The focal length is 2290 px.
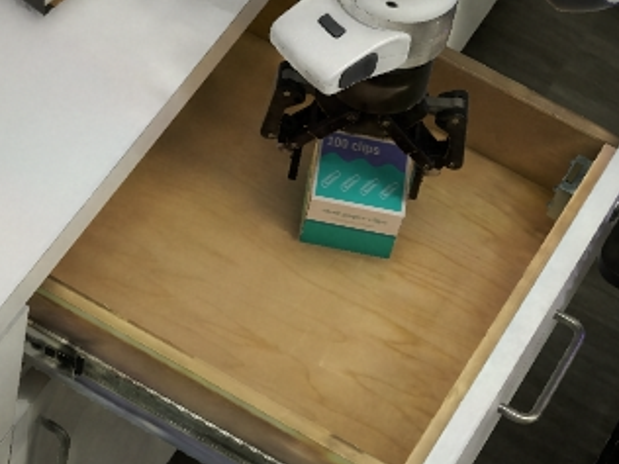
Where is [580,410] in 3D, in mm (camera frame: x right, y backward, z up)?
(308, -2600, -202)

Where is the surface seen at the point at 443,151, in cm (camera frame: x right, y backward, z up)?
(9.9, -169.6, 5.9)

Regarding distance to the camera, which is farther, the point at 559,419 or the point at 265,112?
the point at 559,419

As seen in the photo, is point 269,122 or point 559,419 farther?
point 559,419

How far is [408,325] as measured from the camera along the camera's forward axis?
1743 mm

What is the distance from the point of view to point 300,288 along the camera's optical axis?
174.7cm

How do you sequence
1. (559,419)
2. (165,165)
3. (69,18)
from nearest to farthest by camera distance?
(69,18) < (165,165) < (559,419)

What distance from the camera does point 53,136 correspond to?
1.593 m

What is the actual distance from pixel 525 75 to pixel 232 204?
116.8 centimetres

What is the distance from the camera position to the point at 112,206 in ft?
5.782

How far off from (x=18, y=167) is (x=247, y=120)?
1.011ft

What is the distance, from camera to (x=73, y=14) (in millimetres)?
1662

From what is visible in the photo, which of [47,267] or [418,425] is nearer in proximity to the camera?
[47,267]

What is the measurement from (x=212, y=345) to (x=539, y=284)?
24.7 centimetres

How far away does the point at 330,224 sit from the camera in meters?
1.750

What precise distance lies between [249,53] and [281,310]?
25.4 centimetres

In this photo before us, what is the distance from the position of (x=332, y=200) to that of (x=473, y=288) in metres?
0.137

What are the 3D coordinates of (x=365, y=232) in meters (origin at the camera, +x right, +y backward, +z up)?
(0.043, -1.753, 0.000)

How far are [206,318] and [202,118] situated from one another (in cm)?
19.3

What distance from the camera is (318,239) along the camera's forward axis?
1.767 meters

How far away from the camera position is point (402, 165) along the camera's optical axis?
176.2 cm

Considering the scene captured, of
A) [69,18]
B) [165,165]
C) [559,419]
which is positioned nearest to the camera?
[69,18]

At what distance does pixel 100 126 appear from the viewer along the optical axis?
63.20 inches
